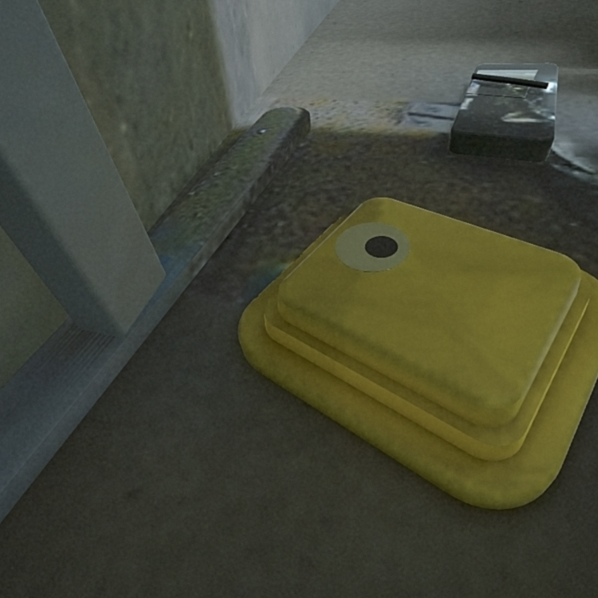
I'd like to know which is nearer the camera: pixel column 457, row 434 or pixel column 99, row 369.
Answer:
Pixel column 457, row 434
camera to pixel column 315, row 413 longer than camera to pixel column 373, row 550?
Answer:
Yes
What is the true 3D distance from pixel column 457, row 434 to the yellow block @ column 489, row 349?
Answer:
About 6.0 cm
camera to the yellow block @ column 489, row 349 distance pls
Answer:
About 29.9 cm
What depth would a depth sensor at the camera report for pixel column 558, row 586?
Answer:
About 25.7 cm
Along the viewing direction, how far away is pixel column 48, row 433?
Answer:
About 32.8 cm
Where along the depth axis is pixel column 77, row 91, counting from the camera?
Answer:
About 29.3 cm
